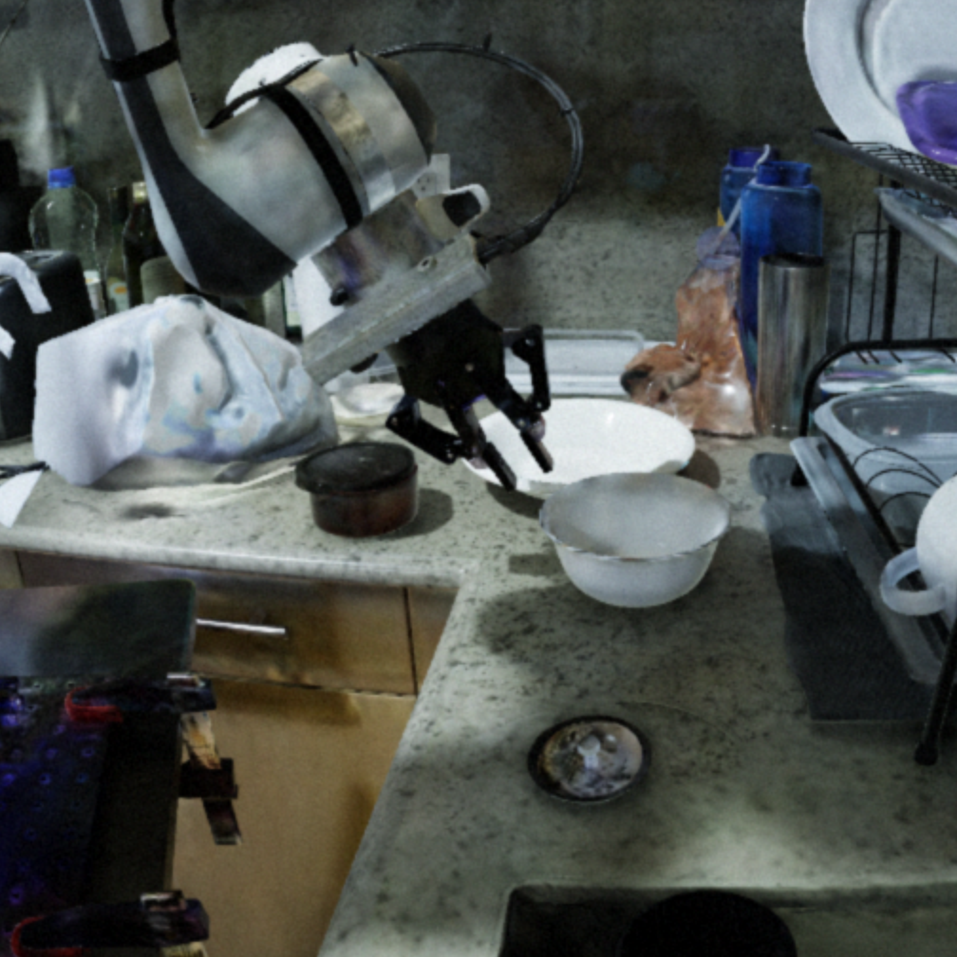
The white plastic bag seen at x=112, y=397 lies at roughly 891 millimeters from the camera.
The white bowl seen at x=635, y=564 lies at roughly 691 millimeters from the camera.
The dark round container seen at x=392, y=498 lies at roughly 840 millimeters from the camera.
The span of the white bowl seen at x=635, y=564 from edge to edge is 121 millimeters.
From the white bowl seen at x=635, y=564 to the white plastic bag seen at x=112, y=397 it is 531 millimeters.
